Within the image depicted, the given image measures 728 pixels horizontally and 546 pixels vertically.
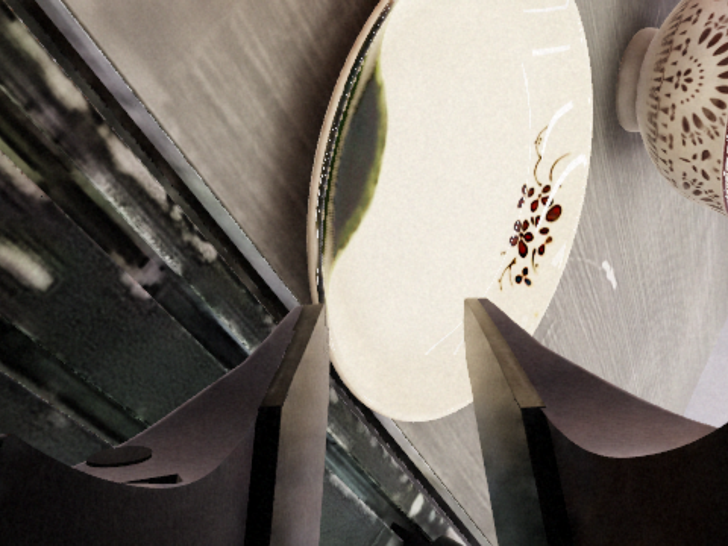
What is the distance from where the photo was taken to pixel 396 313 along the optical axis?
222 millimetres

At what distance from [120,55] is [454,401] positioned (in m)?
0.154

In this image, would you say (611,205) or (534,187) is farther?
(611,205)

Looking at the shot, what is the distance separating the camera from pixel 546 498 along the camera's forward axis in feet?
0.255

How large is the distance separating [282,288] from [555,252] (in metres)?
0.128

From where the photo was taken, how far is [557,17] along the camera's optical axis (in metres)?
0.234

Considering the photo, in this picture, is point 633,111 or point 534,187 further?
point 633,111

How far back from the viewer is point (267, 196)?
0.177 m

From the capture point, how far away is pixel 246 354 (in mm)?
195

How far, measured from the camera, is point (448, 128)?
219 millimetres

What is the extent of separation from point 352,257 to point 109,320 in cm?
7.2

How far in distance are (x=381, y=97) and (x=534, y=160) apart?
0.095 meters

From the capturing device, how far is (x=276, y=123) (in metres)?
0.173

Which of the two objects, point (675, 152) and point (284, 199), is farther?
point (675, 152)

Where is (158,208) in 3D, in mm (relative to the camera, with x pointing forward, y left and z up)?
(152, 45, 14)

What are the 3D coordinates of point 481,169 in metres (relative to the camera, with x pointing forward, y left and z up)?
(0.240, -0.041, 0.036)

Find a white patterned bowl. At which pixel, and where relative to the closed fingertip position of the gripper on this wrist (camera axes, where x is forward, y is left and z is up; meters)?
(715, 112), offset (0.123, -0.128, 0.066)

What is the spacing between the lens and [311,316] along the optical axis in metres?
0.134
